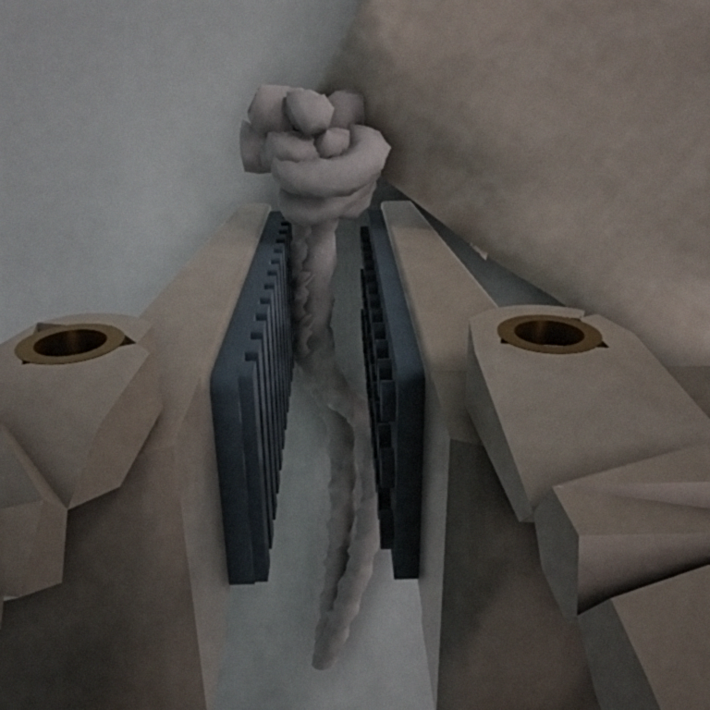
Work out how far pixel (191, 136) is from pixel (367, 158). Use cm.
They're about 6 centimeters apart.
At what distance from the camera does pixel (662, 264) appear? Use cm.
Somewhere near 8 centimeters.
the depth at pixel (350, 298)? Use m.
Around 0.12 meters.
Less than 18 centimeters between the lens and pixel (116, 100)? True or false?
true
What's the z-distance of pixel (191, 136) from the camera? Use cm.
About 13 centimeters.
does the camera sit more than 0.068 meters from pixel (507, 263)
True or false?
true
